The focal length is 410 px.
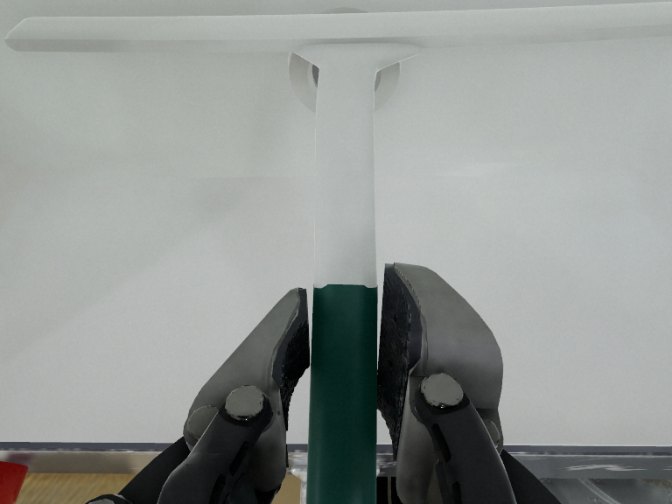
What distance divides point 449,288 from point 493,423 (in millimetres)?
30

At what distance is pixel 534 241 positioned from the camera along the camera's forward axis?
0.23 meters

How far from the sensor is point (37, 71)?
20.3 centimetres

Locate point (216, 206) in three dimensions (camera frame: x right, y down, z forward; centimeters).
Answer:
(-7.2, -2.7, 24.6)

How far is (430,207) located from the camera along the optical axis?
0.24 metres

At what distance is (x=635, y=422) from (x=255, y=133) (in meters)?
0.24

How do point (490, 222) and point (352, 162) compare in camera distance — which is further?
point (490, 222)

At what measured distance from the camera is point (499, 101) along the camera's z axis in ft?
0.70

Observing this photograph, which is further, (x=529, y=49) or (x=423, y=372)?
(x=529, y=49)

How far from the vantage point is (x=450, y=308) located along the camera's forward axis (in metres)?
0.09

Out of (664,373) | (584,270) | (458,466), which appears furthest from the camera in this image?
(584,270)

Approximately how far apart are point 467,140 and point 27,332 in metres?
0.26

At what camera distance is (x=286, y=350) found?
0.341ft

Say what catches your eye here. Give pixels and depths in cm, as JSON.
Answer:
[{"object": "squeegee", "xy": [353, 37], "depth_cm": 14.6}]

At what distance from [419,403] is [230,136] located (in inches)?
7.85

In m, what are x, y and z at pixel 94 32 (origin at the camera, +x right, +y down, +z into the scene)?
(-0.090, -0.082, 0.151)

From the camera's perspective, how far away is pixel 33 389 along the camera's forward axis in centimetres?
19.7

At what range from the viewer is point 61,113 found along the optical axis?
224mm
